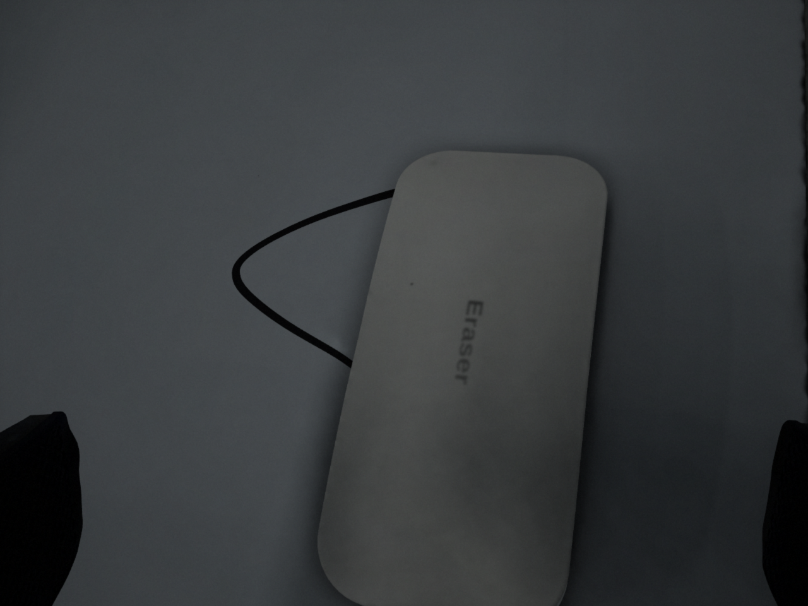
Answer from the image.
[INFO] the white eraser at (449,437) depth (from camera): 19.7 centimeters.
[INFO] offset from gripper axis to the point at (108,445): Left: 9.4 centimeters / down: 6.4 centimeters.
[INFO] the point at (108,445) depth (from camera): 24.6 centimeters.
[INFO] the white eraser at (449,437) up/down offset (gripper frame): Down: 3.6 centimeters.
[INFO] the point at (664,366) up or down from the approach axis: Down.
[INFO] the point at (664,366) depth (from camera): 22.6 centimeters.
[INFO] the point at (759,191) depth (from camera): 24.4 centimeters.
